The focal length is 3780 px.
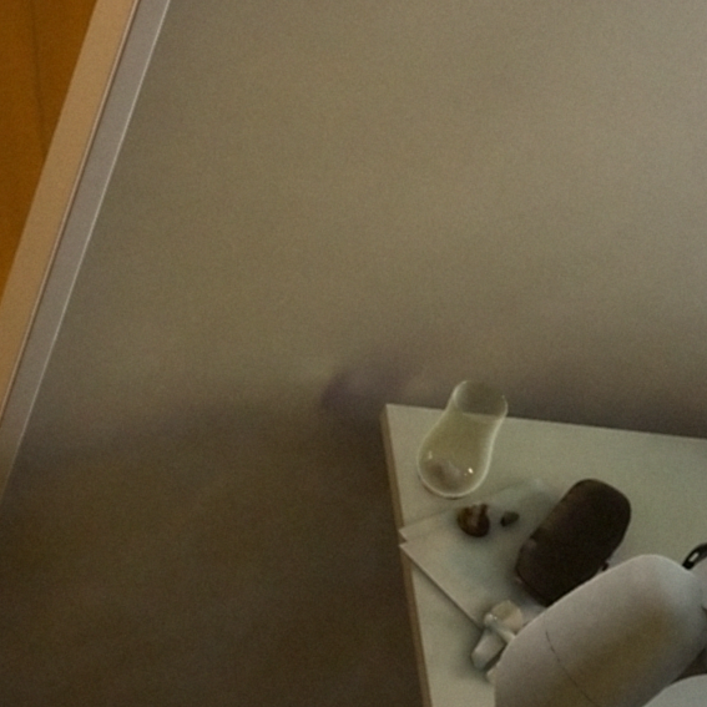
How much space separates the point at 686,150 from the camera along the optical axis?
366.5cm

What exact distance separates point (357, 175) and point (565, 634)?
747mm

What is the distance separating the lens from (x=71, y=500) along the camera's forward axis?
3.95m

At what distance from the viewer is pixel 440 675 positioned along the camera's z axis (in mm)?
3581

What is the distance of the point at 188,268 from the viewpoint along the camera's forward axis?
12.174 ft

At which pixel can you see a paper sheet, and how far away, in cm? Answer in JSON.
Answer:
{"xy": [529, 485], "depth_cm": 378.1}

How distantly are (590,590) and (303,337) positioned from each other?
2.715 feet

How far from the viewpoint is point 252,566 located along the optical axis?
4.07m

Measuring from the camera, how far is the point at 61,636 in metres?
4.12

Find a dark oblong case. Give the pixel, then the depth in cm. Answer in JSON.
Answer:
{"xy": [605, 518], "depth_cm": 371.3}

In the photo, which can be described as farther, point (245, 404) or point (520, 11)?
point (245, 404)

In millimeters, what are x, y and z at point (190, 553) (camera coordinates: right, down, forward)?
(-174, 213, 4036)

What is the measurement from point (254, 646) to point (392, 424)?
0.48 metres

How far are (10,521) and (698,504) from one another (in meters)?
0.72

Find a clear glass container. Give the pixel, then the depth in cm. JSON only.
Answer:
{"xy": [458, 429], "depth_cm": 367.0}

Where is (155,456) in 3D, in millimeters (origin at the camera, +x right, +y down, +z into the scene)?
(-205, 107, 3914)

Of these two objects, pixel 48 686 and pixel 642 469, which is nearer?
pixel 642 469

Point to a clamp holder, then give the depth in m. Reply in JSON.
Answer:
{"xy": [505, 619], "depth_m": 3.637}

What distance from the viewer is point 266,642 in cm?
416.6

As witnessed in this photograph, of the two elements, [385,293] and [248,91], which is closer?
[248,91]

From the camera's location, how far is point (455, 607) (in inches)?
143.49
